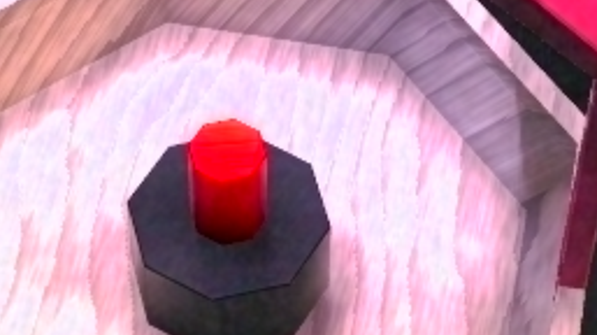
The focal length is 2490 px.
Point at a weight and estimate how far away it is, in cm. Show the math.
Position in the image: (212, 280)
Edges: (132, 257), (327, 216)
Size in pixels = √((327 − 132)² + (257 − 216)²) = 199 px
Real size ≈ 2.5 cm
Distance from the camera = focal length × real size ÷ size in pixels = 2490 × 2.5 ÷ 199 = 31.3 cm
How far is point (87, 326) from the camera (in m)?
0.320
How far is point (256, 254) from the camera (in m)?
0.308
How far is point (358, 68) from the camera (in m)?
0.341
